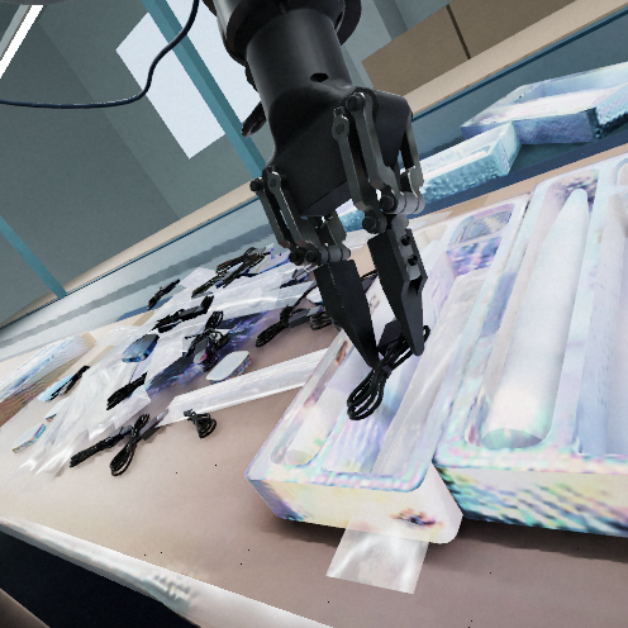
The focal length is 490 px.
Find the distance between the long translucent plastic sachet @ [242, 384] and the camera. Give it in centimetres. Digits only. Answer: 40.7
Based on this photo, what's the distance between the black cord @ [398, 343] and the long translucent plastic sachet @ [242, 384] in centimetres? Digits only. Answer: 19.9
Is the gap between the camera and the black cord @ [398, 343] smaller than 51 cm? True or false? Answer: True
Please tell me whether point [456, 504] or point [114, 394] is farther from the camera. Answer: point [114, 394]
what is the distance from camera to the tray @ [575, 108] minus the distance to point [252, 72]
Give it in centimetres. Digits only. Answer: 23.7
